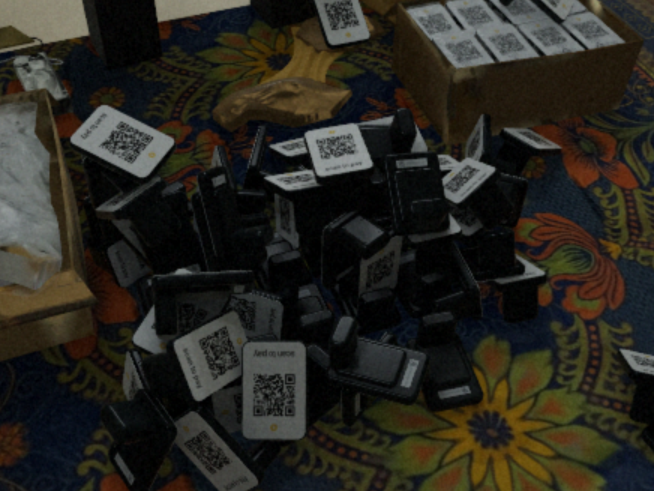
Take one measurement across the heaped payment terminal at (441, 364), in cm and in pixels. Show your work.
Real size ≈ 16.8 cm
Opposite edges: (425, 315), (457, 408)
Size in pixels = √((457 − 425)² + (408 − 315)²) = 98 px
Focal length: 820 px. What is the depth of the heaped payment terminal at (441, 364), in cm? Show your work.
Depth = focal length × real size ÷ size in pixels = 820 × 16.8 ÷ 98 = 140.6 cm
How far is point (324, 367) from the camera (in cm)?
134.0
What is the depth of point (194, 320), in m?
1.277
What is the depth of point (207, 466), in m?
1.242
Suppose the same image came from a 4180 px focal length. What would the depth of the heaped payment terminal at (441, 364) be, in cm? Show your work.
Depth = focal length × real size ÷ size in pixels = 4180 × 16.8 ÷ 98 = 716.6 cm
